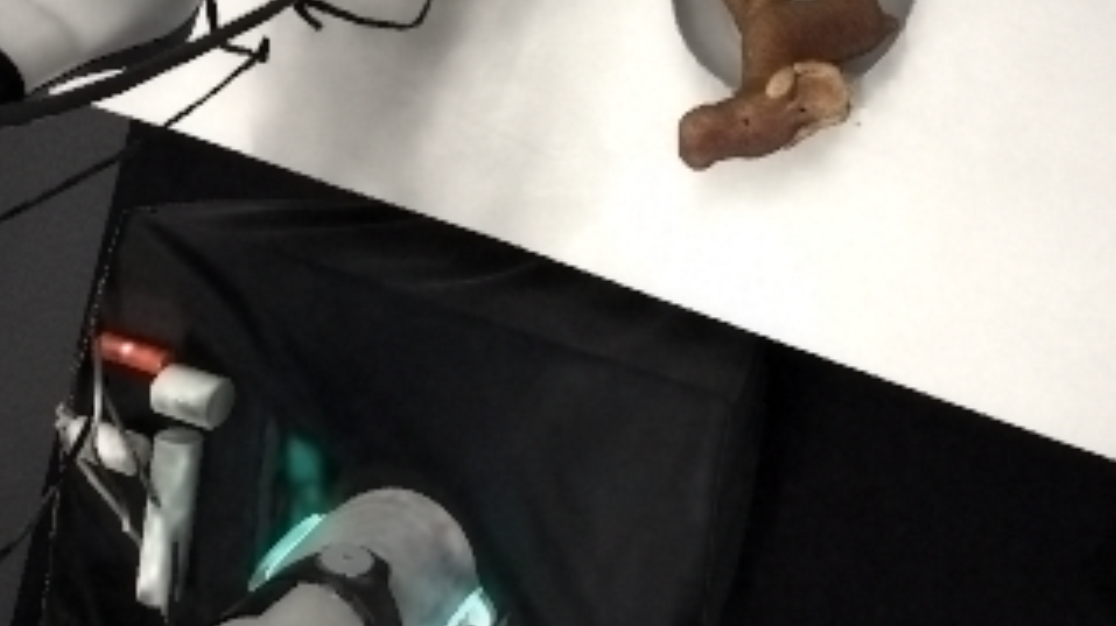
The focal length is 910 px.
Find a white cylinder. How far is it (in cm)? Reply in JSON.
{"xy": [180, 442], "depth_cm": 76.5}
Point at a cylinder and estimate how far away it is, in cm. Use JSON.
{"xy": [197, 396], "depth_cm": 74.8}
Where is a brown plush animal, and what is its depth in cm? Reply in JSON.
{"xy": [802, 40], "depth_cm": 61.9}
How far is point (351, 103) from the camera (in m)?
0.796
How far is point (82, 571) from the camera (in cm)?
84.3
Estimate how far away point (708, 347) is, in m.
0.884
